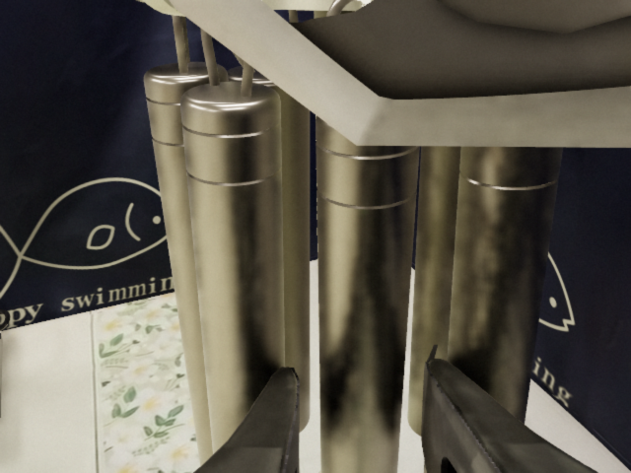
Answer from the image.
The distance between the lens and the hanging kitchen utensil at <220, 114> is 8.6 centimeters.
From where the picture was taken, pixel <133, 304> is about 75.4 centimeters away.
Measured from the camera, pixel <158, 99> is 10.7 centimeters away.
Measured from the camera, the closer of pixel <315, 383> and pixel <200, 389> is pixel <200, 389>.
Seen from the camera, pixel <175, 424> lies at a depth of 57.4 centimeters.
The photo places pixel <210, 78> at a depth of 9.4 centimeters.
